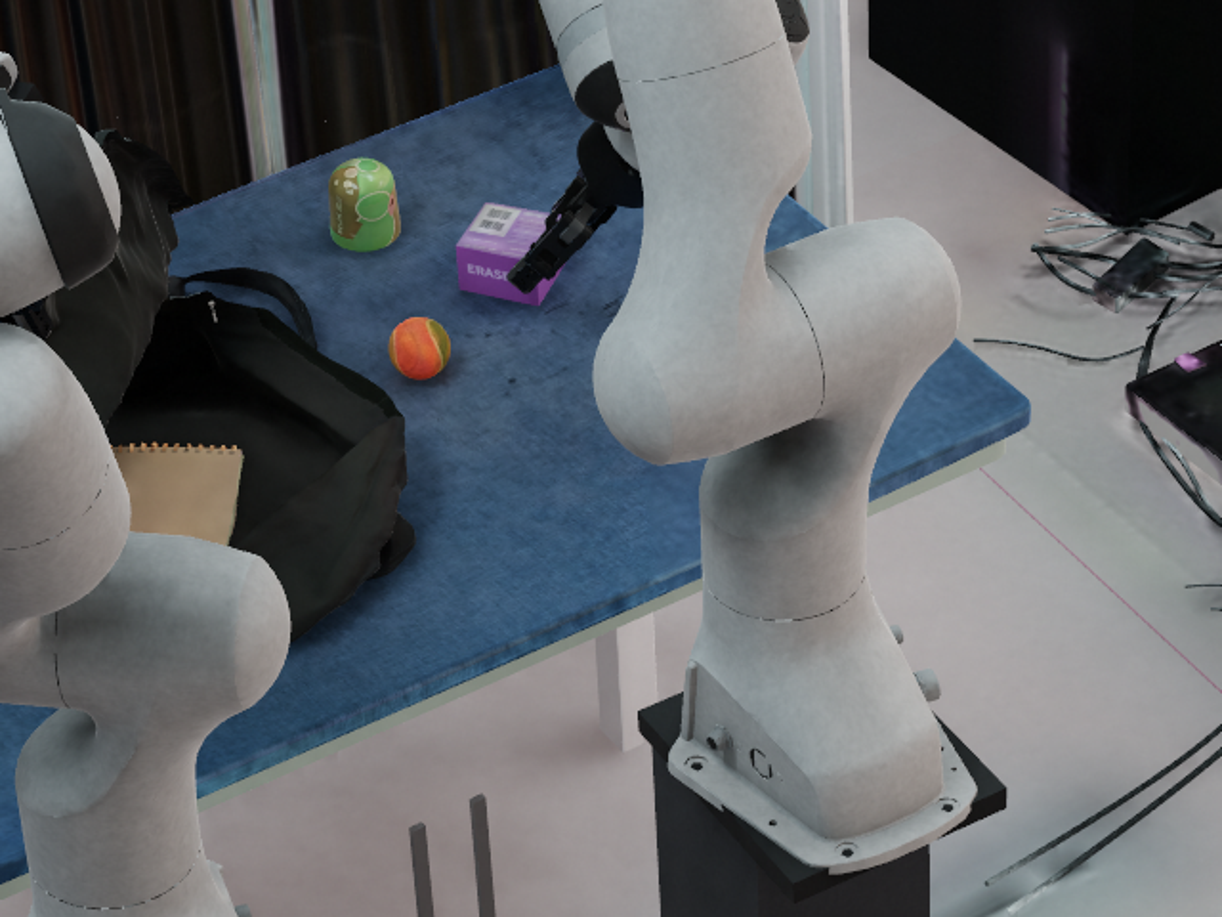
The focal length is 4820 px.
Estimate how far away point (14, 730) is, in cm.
336.9
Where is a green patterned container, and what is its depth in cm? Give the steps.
Location: (358, 226)
Edges: (330, 224), (398, 218)
Size in pixels = sqrt((398 - 330)**2 + (224 - 218)**2) = 68 px
True size ~ 5.4 cm
Depth = focal length * true size / size in pixels = 4820 * 5.4 / 68 = 382.8 cm
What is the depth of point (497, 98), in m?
3.940
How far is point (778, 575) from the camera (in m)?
3.169
